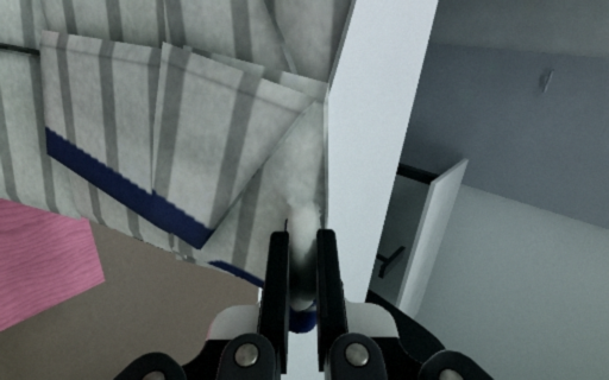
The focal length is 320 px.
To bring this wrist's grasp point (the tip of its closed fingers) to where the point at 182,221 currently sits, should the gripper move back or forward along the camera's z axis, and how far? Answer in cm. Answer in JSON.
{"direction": "forward", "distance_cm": 1.8}

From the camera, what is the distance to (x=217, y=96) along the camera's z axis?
0.356 feet

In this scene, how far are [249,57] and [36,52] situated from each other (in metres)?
0.124

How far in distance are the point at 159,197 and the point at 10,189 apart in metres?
0.115

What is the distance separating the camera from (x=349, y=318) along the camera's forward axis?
3.23 inches

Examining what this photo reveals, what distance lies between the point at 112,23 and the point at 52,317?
0.381 m

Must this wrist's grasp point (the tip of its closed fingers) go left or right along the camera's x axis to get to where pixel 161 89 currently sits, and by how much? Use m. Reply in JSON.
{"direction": "left", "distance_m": 0.050}

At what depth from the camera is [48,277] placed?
0.257 m

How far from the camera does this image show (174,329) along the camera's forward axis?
1.715ft

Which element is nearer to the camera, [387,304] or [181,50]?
[181,50]

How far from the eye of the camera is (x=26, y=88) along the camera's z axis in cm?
15.6

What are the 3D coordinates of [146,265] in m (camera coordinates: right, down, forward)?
(-0.215, 0.103, 0.441)

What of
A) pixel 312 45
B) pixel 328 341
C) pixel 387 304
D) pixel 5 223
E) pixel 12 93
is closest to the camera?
pixel 328 341

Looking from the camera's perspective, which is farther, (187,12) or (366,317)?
(187,12)

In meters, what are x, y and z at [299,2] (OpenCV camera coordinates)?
(-0.002, -0.057, 0.098)

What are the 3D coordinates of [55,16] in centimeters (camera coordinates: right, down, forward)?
(-10.6, -7.4, 13.8)

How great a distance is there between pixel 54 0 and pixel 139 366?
0.152 meters

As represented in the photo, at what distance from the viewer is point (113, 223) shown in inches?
6.37

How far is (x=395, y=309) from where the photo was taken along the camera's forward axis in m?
1.489

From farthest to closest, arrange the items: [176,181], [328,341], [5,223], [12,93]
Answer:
1. [5,223]
2. [12,93]
3. [176,181]
4. [328,341]

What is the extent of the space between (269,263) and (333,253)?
0.063 feet

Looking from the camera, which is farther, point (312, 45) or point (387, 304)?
point (387, 304)

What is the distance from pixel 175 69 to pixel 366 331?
0.328ft

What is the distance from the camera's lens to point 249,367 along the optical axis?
2.66 inches

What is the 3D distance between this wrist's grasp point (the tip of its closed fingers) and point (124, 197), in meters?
0.084

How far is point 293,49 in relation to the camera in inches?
4.17

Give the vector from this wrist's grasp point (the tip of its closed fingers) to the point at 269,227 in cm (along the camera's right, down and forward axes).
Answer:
(-1.3, -0.7, 0.8)
